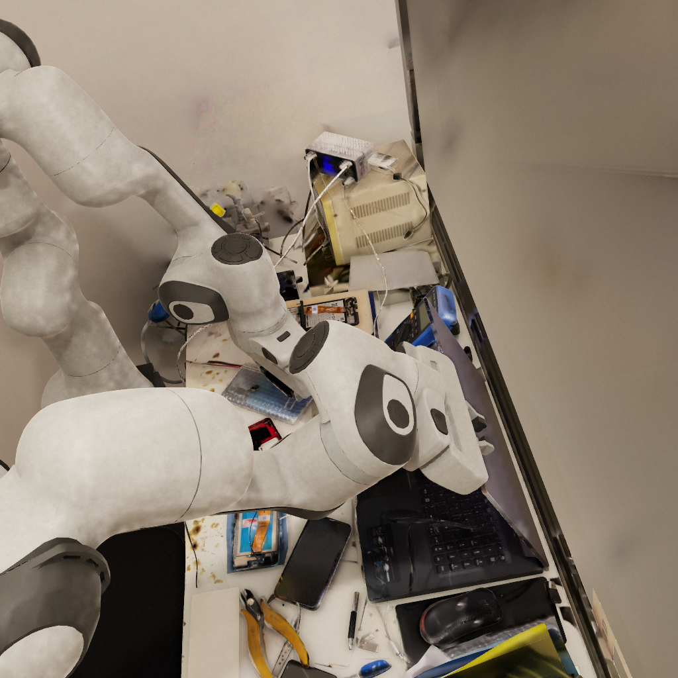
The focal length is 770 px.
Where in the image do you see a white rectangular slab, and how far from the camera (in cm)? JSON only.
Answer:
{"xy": [210, 607], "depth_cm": 113.5}

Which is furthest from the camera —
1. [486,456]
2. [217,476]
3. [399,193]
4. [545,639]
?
[399,193]

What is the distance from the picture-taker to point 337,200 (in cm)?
144.9

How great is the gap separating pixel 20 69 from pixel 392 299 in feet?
2.577

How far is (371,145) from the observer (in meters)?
1.465

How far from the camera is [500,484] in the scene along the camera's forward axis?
1016 mm

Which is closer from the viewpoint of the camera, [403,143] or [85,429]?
[85,429]

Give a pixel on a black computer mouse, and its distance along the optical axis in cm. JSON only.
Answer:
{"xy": [468, 606], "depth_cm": 104.2}

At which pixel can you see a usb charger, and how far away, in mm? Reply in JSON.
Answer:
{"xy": [341, 151], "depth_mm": 1464}

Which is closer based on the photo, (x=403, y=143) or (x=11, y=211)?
(x=11, y=211)

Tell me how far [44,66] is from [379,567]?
0.808 m

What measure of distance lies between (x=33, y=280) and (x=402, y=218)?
0.709 metres

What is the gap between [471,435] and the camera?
3.015ft

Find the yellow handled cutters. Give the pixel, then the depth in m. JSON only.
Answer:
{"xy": [273, 623], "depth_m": 1.091}

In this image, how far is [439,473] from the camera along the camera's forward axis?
2.846ft

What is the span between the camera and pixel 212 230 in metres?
1.168

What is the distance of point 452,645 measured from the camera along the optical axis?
3.397ft

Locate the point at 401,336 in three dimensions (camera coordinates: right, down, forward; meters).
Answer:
(0.111, -0.005, 1.359)

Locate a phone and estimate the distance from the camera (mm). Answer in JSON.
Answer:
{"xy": [298, 575], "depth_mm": 1135}

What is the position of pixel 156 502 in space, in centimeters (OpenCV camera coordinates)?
(-13.4, 12.1, 56.5)

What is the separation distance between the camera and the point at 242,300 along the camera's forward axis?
1.094 m

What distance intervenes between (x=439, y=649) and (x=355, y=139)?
3.051 feet
